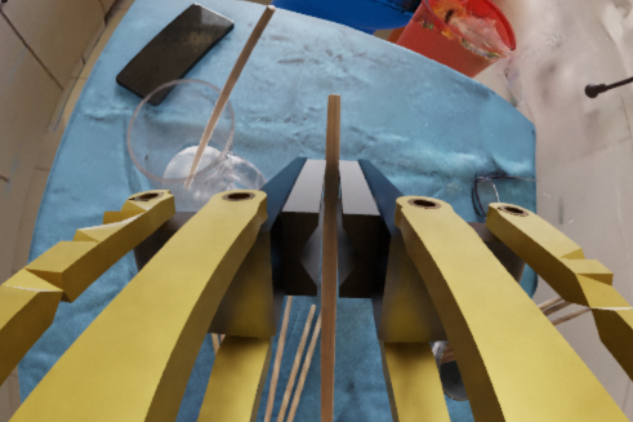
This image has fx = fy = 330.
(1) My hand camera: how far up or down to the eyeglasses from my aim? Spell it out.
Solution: down by eighty millimetres
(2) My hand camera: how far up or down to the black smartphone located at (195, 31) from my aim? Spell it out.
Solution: up by one hundred fifty-one millimetres
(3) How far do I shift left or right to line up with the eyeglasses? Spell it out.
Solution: right by two hundred seventeen millimetres
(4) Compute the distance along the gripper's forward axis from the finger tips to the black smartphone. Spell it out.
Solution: three hundred three millimetres
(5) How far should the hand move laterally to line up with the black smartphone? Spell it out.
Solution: left by one hundred eighty-four millimetres
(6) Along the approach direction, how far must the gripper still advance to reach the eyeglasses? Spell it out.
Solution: two hundred ninety-two millimetres
